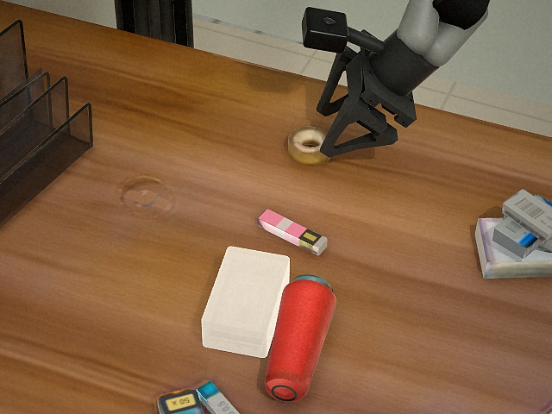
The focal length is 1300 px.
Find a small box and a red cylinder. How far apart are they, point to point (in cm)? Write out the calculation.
Small box: at (533, 210), depth ≈ 124.3 cm
Red cylinder: at (300, 317), depth ≈ 116.9 cm
Offset in the image plane ≈ 24.3 cm
Depth offset = 124.3 − 116.9 = 7.4 cm
Straight-line distance = √(offset in the image plane² + depth offset²) = √(24.3² + 7.4²) = 25.4 cm
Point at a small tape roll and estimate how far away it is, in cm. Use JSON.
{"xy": [307, 153], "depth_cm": 136.6}
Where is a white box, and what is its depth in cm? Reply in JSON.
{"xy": [234, 329], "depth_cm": 117.3}
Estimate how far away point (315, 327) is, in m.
1.168
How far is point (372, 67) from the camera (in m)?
1.298
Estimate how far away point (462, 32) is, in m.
1.287
